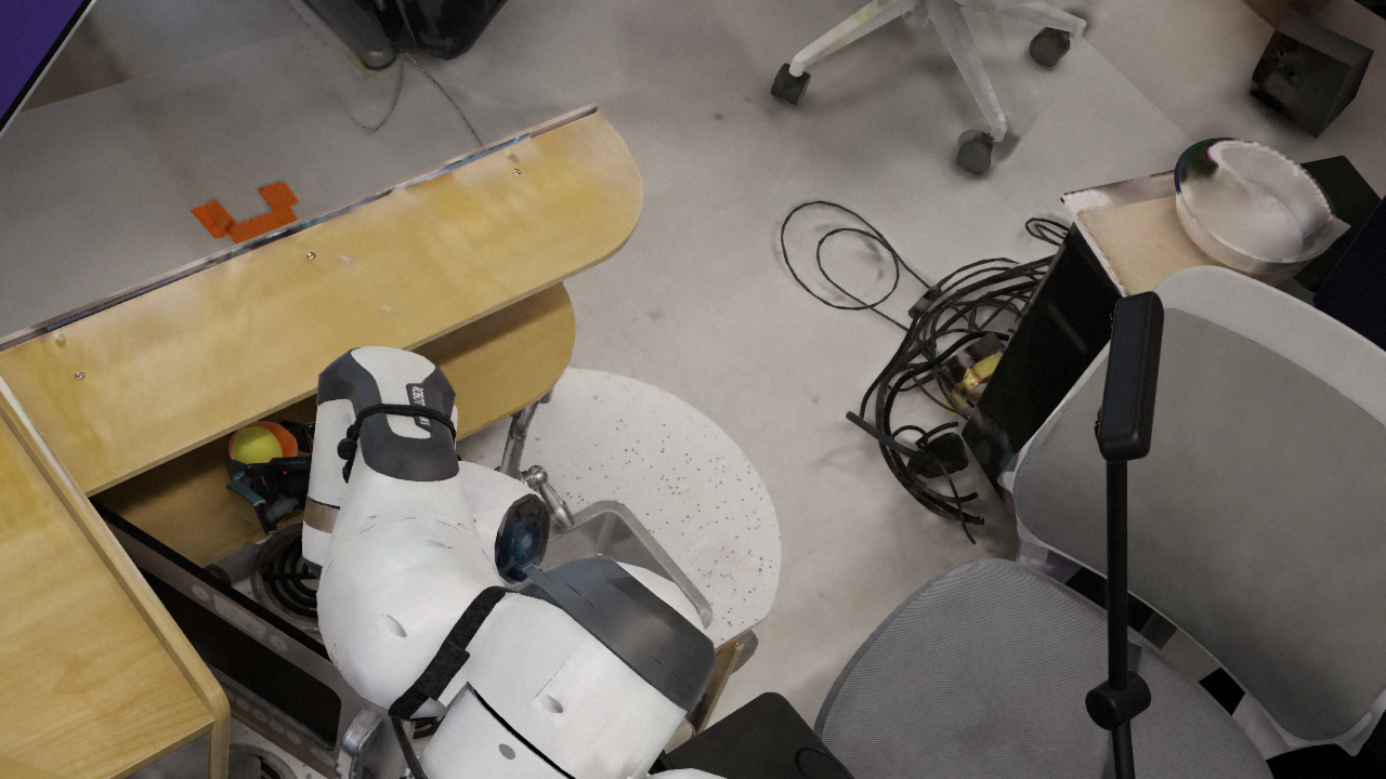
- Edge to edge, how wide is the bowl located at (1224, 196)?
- 22 cm.
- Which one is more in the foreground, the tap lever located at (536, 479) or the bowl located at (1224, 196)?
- The tap lever.
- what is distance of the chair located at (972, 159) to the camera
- 331 cm.
